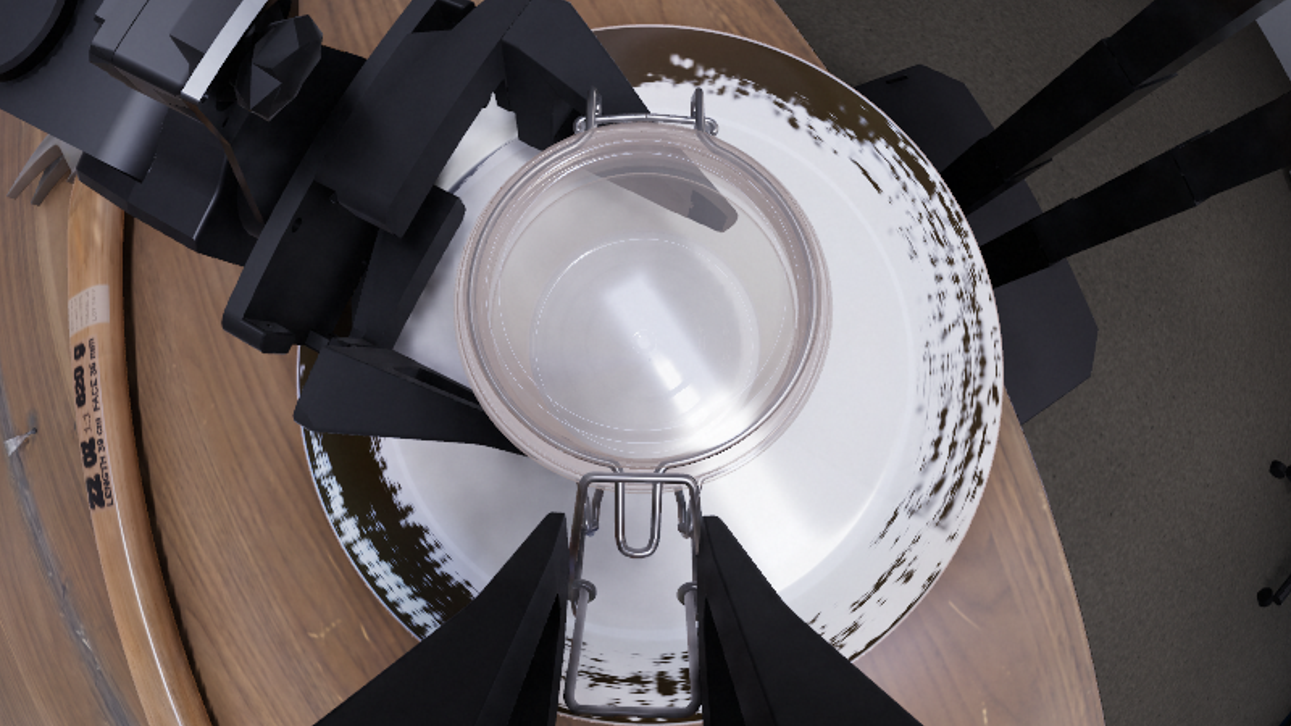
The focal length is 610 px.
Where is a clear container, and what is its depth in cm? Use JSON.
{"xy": [580, 344], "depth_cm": 11.2}
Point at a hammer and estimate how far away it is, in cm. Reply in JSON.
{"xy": [105, 442], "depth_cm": 20.1}
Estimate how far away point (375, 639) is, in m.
0.226
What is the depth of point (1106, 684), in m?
1.081
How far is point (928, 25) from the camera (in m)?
1.041
